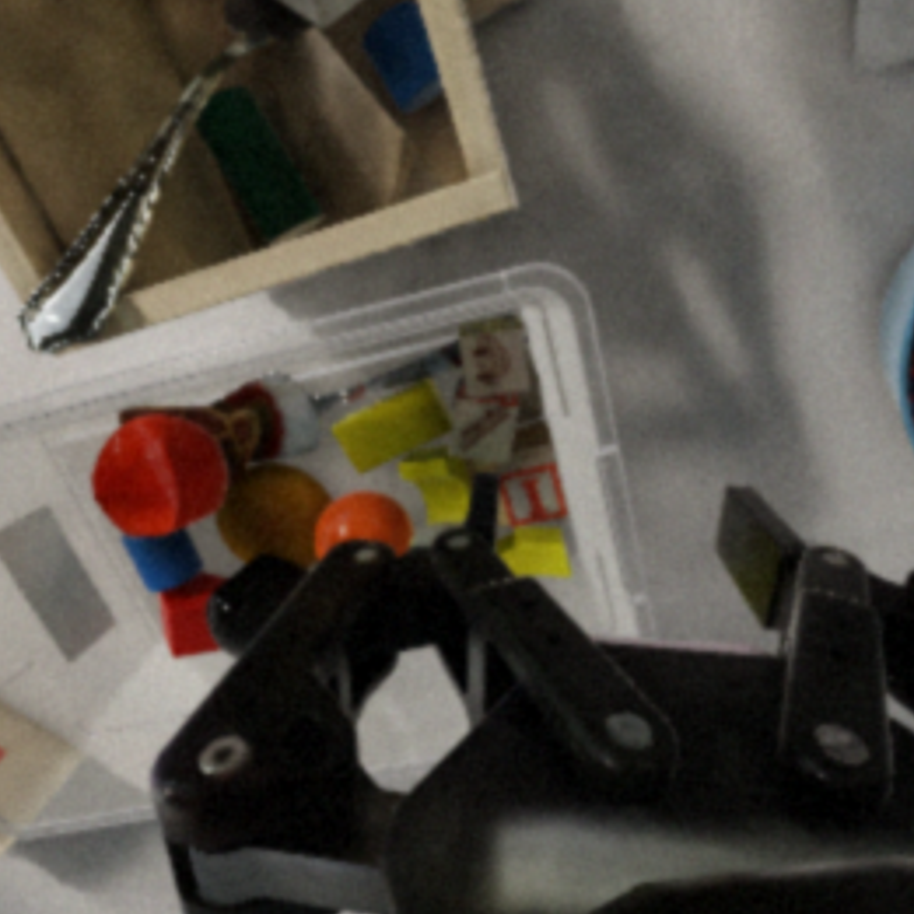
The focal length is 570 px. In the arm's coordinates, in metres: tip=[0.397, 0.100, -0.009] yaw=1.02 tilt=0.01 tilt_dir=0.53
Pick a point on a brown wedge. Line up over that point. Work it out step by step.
Brown wedge: pixel (327, 96)
Where the gripper would land: (589, 451)
Gap right in the image ≈ -0.105 m
Gap up in the image ≈ 0.122 m
Image right, in the arm's axes = (cos(yaw), sin(yaw)) = (cos(1.02), sin(1.02)) = (0.523, 0.852)
Image up, in the arm's axes = (-sin(yaw), cos(yaw)) = (-0.852, 0.523)
Move = gap right · image right + gap up · image up = -0.105 · (0.523, 0.852) + 0.122 · (-0.852, 0.523) = (-0.159, -0.026) m
Goal = tip + move = (0.397, 0.100) + (-0.159, -0.026) = (0.238, 0.074) m
Distance to move = √((-0.159)² + (-0.026)²) = 0.161 m
Lined up already (within 0.02 m)? 0.161 ≥ 0.02, so no
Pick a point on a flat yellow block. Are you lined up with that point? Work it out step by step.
Flat yellow block: pixel (407, 407)
Where the gripper would land: (589, 451)
Gap right in the image ≈ -0.083 m
Gap up in the image ≈ -0.012 m (measured parallel to the ground, though from here the point appears above the landing spot)
Image right, in the arm's axes = (cos(yaw), sin(yaw)) = (cos(1.02), sin(1.02)) = (0.523, 0.852)
Image up, in the arm's axes = (-sin(yaw), cos(yaw)) = (-0.852, 0.523)
Move = gap right · image right + gap up · image up = -0.083 · (0.523, 0.852) + (-0.012) · (-0.852, 0.523) = (-0.033, -0.077) m
Goal = tip + move = (0.397, 0.100) + (-0.033, -0.077) = (0.364, 0.023) m
Distance to move = √((-0.033)² + (-0.077)²) = 0.084 m
Lined up (within 0.02 m)? 0.084 ≥ 0.02, so no
